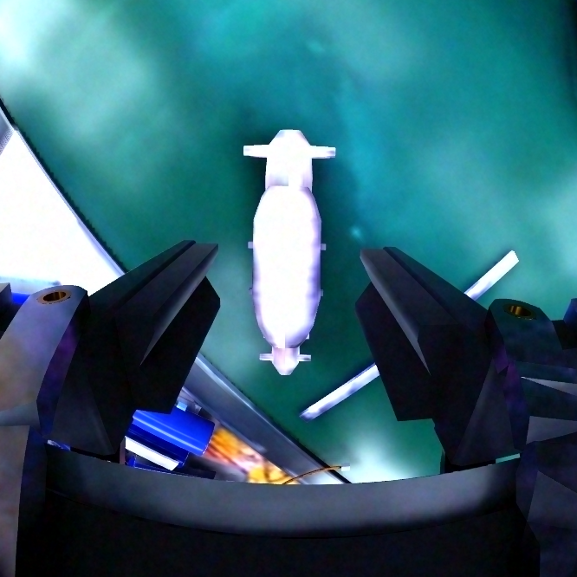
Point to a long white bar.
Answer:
(355, 385)

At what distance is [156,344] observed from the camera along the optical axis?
0.065 m

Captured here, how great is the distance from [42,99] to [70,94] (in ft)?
0.065

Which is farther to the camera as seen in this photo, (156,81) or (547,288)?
(547,288)

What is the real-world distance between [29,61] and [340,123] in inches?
6.51

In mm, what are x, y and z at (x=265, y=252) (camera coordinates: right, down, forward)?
(-8, -12, 110)

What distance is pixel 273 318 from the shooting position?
0.119 m

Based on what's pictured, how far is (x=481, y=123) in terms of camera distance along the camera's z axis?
0.395 feet

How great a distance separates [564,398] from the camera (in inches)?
0.97

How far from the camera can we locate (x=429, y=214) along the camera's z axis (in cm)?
13.6

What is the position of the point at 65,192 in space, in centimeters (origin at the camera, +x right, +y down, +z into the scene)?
(-11.0, -4.5, 13.5)

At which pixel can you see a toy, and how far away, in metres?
(279, 217), 0.105 metres

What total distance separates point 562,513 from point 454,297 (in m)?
0.052

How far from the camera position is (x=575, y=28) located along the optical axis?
3.69 inches

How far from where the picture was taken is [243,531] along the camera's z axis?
0.020 metres

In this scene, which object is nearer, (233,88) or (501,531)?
(501,531)

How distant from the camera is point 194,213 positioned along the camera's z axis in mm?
139

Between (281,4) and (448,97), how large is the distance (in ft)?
0.271

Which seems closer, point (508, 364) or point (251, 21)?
point (508, 364)
